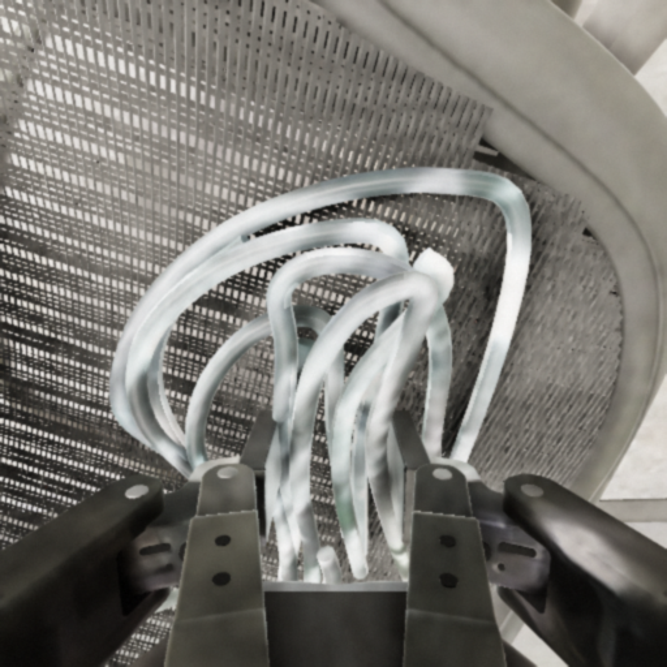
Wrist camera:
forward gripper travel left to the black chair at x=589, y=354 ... 1.7 centimetres.
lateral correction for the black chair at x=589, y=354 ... Right.
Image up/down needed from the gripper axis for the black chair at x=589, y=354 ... Up.
